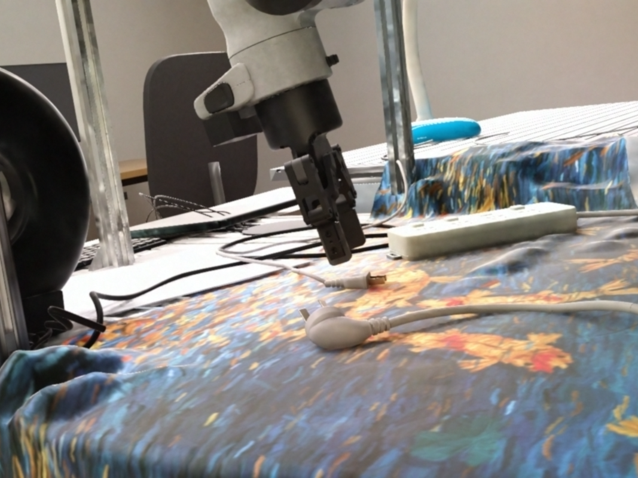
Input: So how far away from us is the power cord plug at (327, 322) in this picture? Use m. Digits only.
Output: 0.633
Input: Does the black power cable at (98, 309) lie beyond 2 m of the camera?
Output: No.
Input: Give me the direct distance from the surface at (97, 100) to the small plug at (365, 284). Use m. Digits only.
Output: 0.473
